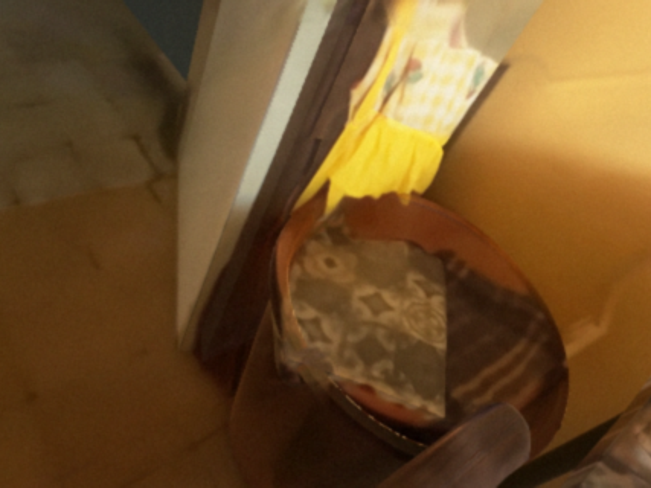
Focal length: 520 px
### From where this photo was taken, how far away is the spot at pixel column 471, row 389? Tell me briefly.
735 mm or so.

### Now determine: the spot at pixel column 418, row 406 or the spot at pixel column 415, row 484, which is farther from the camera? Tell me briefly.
Farther: the spot at pixel column 418, row 406

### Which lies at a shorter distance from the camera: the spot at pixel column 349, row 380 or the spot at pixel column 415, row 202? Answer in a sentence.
The spot at pixel column 349, row 380 is closer.

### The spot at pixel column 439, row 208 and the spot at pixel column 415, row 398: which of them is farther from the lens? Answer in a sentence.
The farther one is the spot at pixel column 439, row 208.

